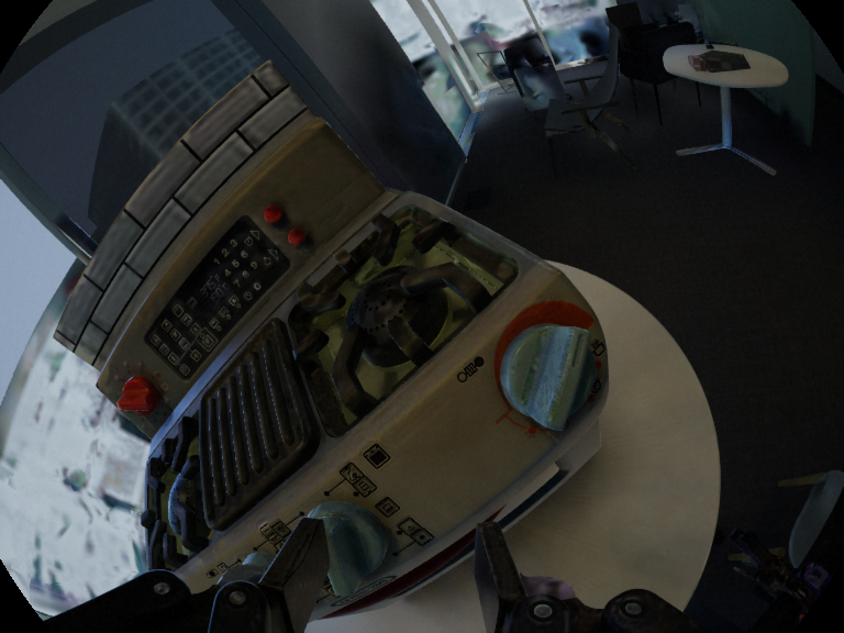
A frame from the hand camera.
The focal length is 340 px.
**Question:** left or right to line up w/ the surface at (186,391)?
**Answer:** left

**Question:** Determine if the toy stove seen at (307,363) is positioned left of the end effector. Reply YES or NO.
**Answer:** YES

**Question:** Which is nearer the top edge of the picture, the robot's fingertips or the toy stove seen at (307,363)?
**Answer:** the toy stove seen at (307,363)

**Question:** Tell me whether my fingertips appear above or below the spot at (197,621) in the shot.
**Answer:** above

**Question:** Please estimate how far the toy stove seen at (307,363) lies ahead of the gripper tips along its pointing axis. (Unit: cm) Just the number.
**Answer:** 9.0

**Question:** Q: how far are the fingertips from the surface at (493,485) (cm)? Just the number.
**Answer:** 5.7

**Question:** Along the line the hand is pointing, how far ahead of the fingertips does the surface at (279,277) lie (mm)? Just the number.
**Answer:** 167

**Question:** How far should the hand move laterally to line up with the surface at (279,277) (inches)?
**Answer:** left 4.4

